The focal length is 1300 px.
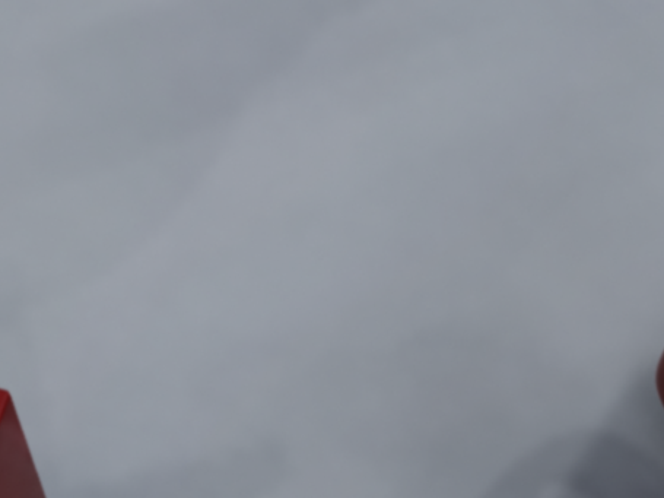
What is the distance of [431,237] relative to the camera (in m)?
0.306

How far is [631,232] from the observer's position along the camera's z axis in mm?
310

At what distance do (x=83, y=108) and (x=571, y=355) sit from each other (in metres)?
0.131

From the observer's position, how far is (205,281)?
29.7 cm

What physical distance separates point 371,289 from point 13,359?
8.2 centimetres

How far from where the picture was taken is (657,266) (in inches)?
12.03

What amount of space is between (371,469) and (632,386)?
0.061m

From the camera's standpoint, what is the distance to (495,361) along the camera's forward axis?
0.290 m

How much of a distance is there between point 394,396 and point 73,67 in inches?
4.66

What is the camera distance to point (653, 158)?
32.1cm

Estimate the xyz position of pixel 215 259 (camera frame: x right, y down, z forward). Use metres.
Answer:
(-0.027, 0.002, 0.300)

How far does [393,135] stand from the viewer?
32.1 cm

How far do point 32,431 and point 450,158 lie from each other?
11.9 centimetres

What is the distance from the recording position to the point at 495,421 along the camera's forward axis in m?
0.283

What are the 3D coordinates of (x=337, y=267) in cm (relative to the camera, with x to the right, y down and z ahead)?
(0.1, 0.4, 30.1)

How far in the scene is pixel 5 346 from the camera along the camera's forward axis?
28.5 cm

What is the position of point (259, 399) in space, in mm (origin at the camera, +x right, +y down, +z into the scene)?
(-16, 33, 282)
